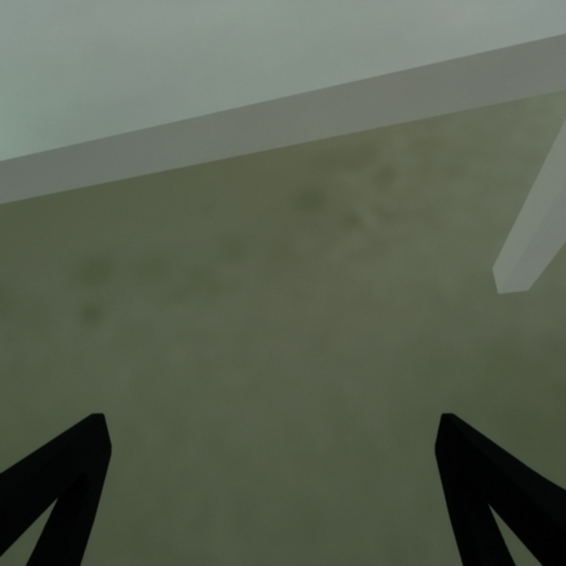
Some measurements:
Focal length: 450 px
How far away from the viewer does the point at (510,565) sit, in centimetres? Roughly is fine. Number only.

10

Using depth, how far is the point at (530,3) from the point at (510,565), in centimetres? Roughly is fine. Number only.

20

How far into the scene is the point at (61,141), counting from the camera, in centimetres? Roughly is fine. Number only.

22

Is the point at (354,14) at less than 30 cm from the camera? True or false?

true

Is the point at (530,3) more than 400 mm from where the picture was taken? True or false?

false

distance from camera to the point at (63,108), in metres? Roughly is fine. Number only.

0.23

